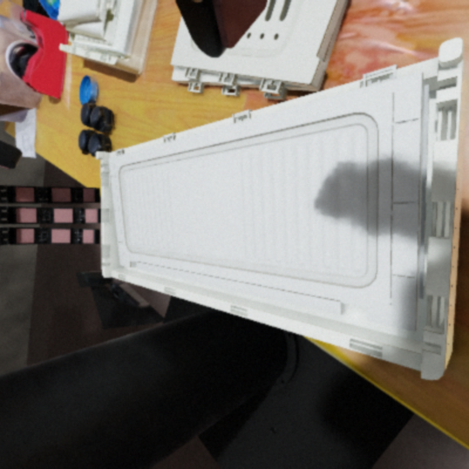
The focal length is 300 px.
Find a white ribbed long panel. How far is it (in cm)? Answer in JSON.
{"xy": [319, 168], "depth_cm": 26.3}
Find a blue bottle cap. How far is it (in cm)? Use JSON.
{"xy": [86, 90], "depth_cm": 62.4}
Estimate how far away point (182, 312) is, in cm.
78.5
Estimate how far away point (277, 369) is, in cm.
53.7
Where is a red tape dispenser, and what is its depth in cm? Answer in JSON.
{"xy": [49, 65], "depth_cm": 69.0}
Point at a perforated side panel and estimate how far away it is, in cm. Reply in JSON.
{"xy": [179, 75], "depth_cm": 40.7}
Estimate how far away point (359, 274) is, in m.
0.252
